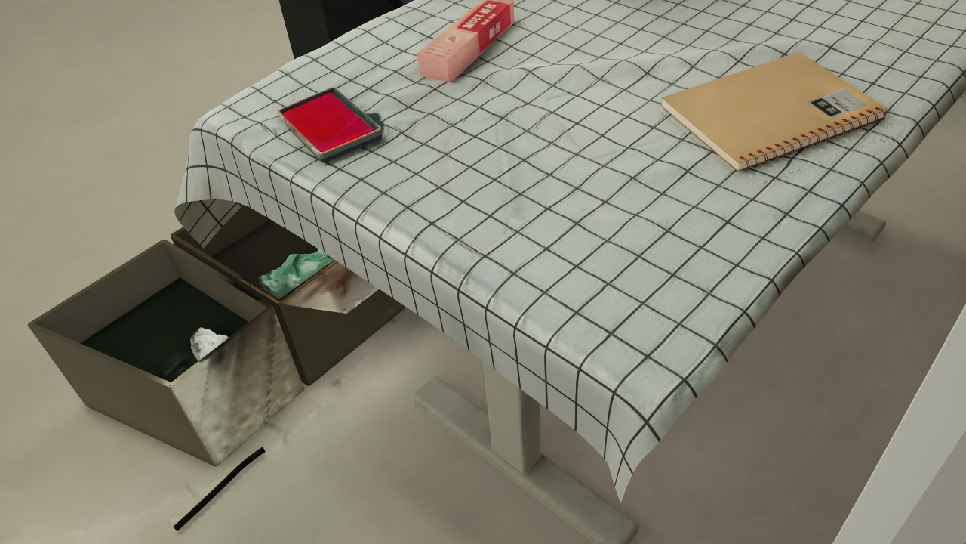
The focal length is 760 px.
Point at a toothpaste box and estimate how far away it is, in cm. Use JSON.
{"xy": [465, 38], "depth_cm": 101.1}
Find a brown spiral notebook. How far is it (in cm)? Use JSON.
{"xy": [786, 85], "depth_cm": 91.7}
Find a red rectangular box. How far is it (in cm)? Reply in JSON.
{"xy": [314, 115], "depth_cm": 93.8}
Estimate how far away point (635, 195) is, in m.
0.81
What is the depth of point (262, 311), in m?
1.39
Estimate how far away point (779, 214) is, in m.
0.77
